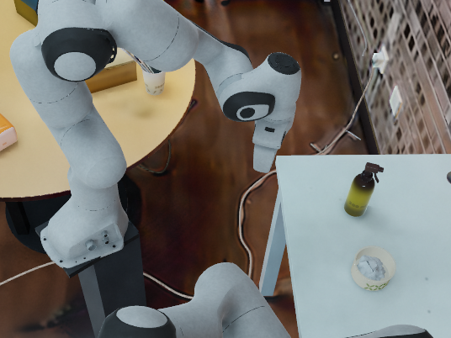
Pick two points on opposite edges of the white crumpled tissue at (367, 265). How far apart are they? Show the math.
Real size ≈ 6.8 cm
Opposite edges: (359, 261), (384, 273)
Size in the image = √((384 − 359)² + (273 − 261)²) = 28 px
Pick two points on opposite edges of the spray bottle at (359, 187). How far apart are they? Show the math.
Real size ≈ 6.1 cm
Opposite edges: (350, 183), (372, 193)
Size in the image = √((372 − 350)² + (193 − 183)²) = 24 px
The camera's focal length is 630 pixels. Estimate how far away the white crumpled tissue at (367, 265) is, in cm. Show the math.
Depth = focal length × real size / size in the image = 630 × 6.8 / 28 = 153.0 cm
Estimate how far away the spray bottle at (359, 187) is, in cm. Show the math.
Depth = focal length × real size / size in the image = 630 × 6.1 / 24 = 160.1 cm
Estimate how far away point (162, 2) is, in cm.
110.1
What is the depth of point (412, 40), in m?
2.386
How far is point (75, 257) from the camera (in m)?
1.558
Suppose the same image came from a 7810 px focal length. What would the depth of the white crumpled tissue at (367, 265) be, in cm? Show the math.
Depth = focal length × real size / size in the image = 7810 × 6.8 / 28 = 1896.7 cm
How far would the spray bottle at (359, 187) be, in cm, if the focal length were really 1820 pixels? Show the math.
Depth = focal length × real size / size in the image = 1820 × 6.1 / 24 = 462.6 cm
